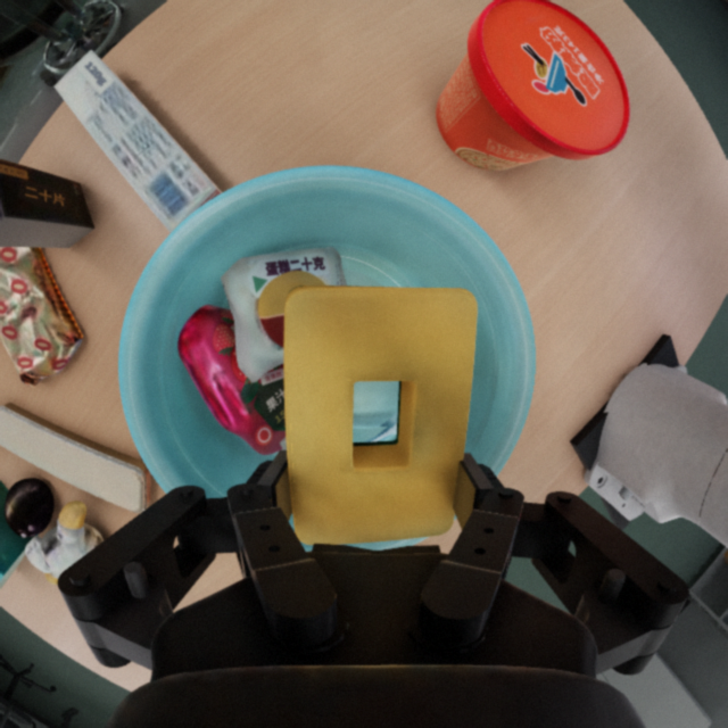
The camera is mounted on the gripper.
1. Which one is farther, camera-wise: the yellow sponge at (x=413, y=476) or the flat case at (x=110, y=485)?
The flat case.
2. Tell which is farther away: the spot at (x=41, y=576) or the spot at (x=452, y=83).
The spot at (x=41, y=576).
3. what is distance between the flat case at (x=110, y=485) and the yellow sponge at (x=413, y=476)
280 mm.
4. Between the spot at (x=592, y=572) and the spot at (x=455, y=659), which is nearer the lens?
The spot at (x=455, y=659).
